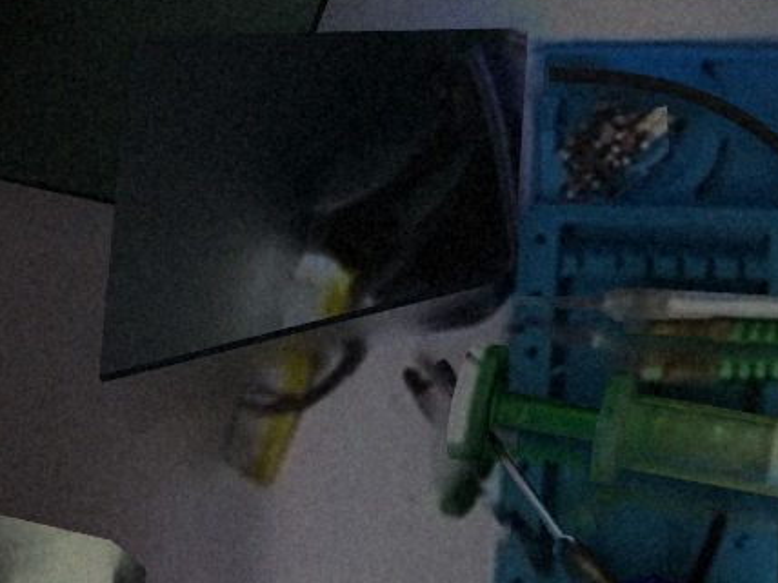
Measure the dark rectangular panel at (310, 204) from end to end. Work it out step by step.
Real span ~ 10.6 cm
Endpoints: (114, 209), (517, 200)
Span in pixels = sqrt((517 - 114)**2 + (209 - 200)**2) = 403 px
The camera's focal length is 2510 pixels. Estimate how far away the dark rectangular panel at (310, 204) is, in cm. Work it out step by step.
Distance from the camera = focal length * real span / span in pixels = 2510 * 10.6 / 403 = 66.0 cm
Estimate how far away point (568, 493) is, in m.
0.648
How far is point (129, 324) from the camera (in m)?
0.649
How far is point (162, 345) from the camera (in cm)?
64.8
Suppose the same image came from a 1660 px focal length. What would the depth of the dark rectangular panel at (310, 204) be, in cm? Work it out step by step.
Distance from the camera = focal length * real span / span in pixels = 1660 * 10.6 / 403 = 43.7 cm
